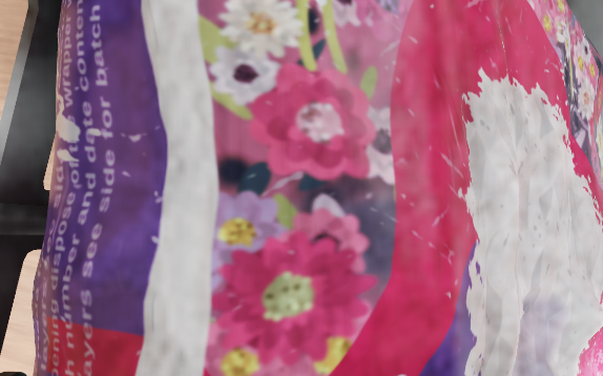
Measured in 3D, the distance from point (506,272) to point (421,18) is 3.9 cm.
The camera depth at point (113,305) is 7.1 cm.
From the viewpoint of this photo, point (140,88) is 7.6 cm away.
Point (140,88) and point (117,102) are 0.4 cm apart.
Point (421,18) has a depth from the camera of 8.2 cm.
Relative to the camera, point (506,272) sits at a depth of 9.0 cm.
distance from point (99,15) to point (113,305) is roughly 3.5 cm
The picture puts point (99,15) at a depth of 7.9 cm.
